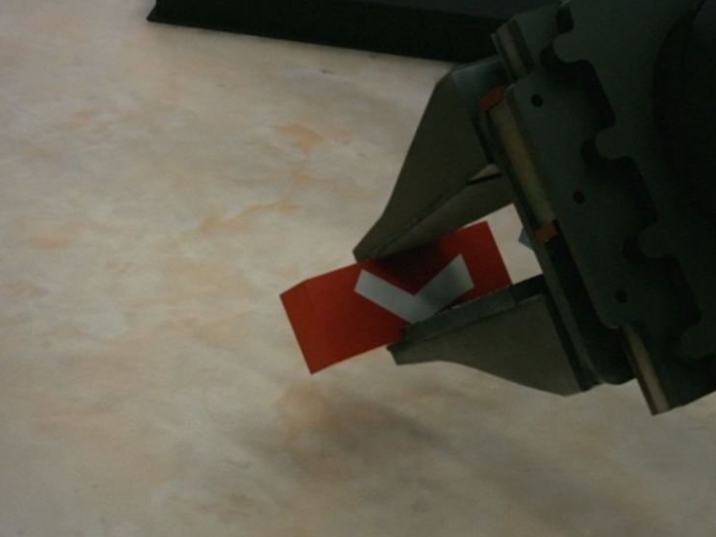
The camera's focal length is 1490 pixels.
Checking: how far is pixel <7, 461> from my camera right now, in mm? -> Looks like 370 millimetres.
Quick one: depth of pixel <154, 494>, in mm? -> Pixel <154, 494> sits about 364 millimetres away.
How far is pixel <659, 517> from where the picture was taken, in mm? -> Roughly 372 millimetres from the viewpoint.
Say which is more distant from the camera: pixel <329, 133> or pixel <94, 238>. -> Pixel <329, 133> is further.
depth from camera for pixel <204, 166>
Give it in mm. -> The depth is 509 millimetres.
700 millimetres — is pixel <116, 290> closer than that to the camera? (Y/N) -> Y
